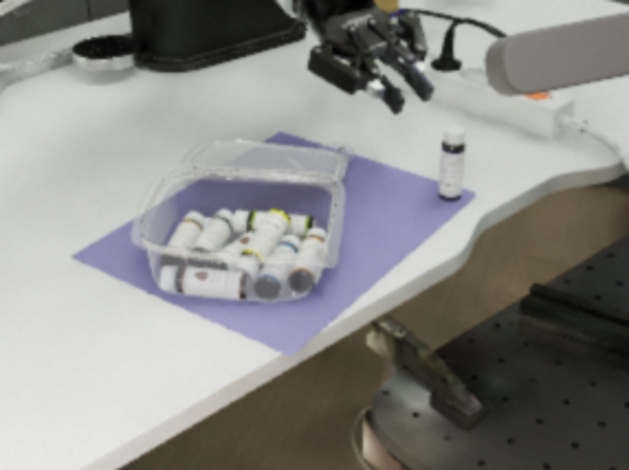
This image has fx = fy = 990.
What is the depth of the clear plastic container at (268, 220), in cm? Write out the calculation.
Physical size ≈ 18.3 cm
Edge pixels: (136, 215), (343, 224)
Apparent size = sqrt((343 - 136)^2 + (224 - 215)^2) = 207 px
Depth = focal length * physical size / apparent size = 990 * 18.3 / 207 = 87.5 cm
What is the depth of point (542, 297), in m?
0.764
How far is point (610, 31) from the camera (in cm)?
47.1
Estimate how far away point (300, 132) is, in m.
1.162
